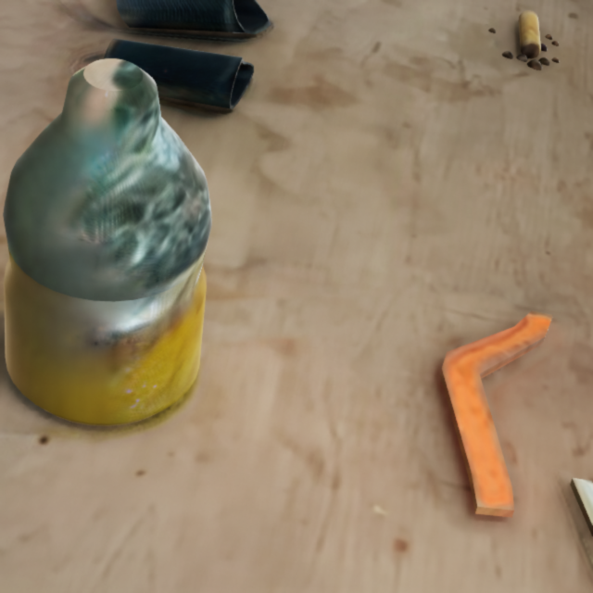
Operator: Report the depth value at the dark flattened tube at (193, 68).
1: 386 mm 2: 628 mm
Robot: 2
Operator: Report the depth value at the surface at (148, 96).
1: 706 mm 2: 447 mm
Robot: 2
Operator: Report the depth value at the orange bent strip at (476, 453).
1: 496 mm 2: 903 mm 3: 273 mm 4: 1642 mm
Robot: 1
Operator: Report the depth value at the glass jar at (130, 351).
1: 475 mm 2: 256 mm 3: 882 mm
Robot: 1
Operator: Report the depth value at the surface at (138, 18).
1: 667 mm 2: 384 mm 3: 222 mm 4: 128 mm
Robot: 1
Operator: Report the depth value at the cigarette butt at (528, 41).
1: 449 mm 2: 680 mm 3: 1030 mm
Robot: 2
Operator: how far between the surface at (590, 496) and the glass jar at (130, 351)
1: 143 mm 2: 37 mm 3: 73 mm
Robot: 1
